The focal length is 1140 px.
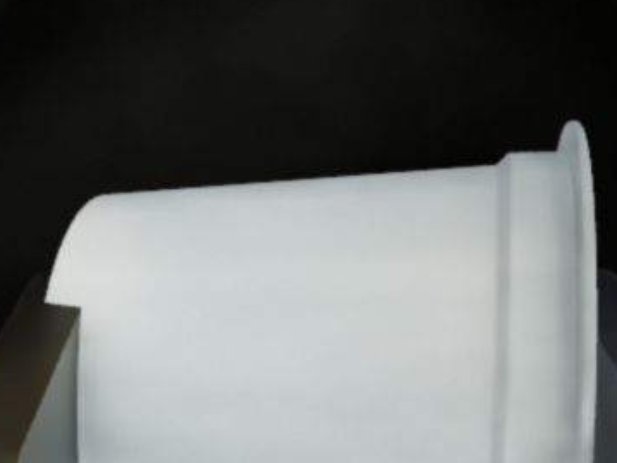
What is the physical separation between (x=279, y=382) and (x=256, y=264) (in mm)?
10

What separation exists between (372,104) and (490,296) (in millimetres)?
90

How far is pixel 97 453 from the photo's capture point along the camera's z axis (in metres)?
0.092

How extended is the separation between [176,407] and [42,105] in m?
0.092

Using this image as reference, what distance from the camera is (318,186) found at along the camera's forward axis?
0.333 ft

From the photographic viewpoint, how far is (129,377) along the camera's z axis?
9.1cm

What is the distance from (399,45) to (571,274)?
90mm

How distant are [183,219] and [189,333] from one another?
12mm

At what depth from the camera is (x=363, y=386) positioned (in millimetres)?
87

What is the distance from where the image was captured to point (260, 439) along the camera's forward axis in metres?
0.089

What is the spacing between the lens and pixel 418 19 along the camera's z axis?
17.0 cm

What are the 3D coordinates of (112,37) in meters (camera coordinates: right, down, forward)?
(-0.029, -0.028, 0.169)

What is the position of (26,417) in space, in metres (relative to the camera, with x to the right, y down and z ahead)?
(-0.019, 0.012, 0.076)

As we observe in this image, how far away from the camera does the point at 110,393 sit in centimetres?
9.2

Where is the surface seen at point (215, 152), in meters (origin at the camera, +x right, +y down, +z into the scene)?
(-0.014, -0.012, 0.176)

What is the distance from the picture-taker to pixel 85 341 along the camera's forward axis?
0.093 m

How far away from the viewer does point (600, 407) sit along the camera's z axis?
87mm
